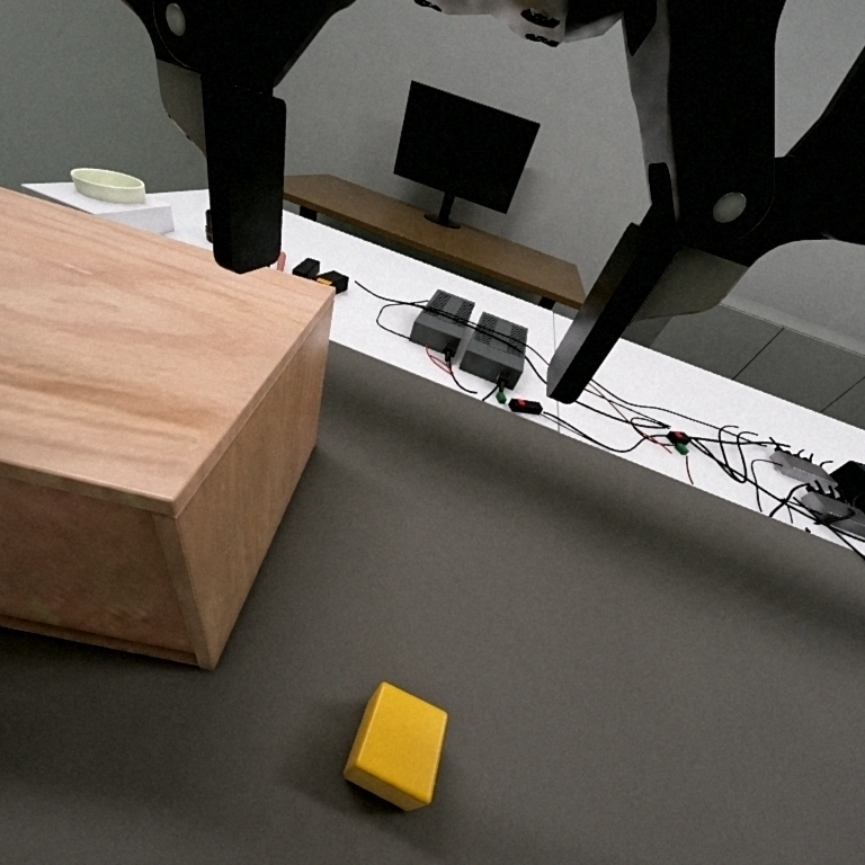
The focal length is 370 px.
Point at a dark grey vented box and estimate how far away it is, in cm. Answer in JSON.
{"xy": [481, 357], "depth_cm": 70.9}
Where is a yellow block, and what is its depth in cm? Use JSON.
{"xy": [408, 749], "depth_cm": 22.9}
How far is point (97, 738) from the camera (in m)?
0.23
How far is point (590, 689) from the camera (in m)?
0.34
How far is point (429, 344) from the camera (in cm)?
76.5
